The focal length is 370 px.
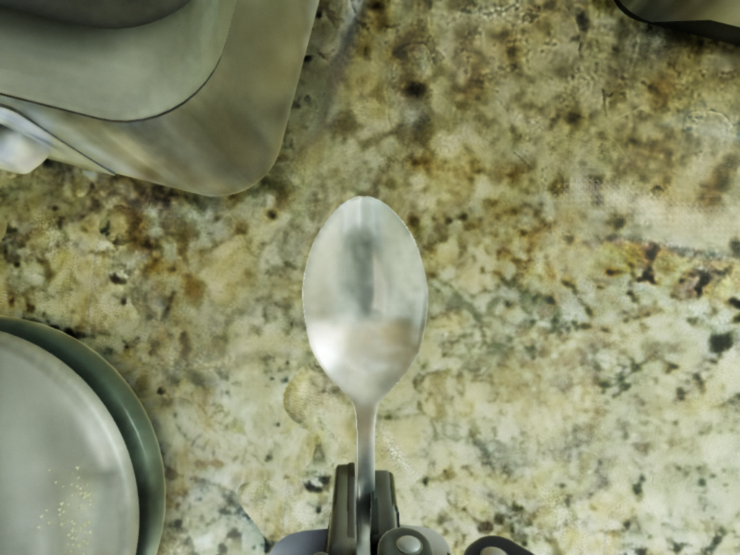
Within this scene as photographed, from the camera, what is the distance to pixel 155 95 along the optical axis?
0.317 ft

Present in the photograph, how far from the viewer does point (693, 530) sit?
0.584 feet

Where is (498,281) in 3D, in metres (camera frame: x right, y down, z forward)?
(0.063, 0.002, 0.181)

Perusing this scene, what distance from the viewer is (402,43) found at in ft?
0.60

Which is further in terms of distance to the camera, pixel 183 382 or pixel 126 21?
pixel 183 382

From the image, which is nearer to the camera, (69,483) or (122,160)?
(122,160)

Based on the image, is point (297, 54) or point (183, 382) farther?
point (183, 382)

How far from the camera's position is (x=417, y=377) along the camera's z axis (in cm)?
18.0

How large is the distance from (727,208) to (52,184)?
0.33 m

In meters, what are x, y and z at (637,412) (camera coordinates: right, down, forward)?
(0.130, 0.066, 0.179)

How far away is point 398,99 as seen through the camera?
18.2 centimetres

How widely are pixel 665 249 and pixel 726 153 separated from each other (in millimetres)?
56

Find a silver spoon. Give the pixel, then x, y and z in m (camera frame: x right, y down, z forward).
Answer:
(386, 310), at (0.006, 0.011, 0.127)

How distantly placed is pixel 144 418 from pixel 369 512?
12.1 cm

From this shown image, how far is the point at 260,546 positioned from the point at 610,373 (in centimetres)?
19.0

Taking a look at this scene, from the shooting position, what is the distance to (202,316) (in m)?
0.18

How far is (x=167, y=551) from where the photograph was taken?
0.18 metres

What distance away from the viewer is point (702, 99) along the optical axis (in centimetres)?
18.1
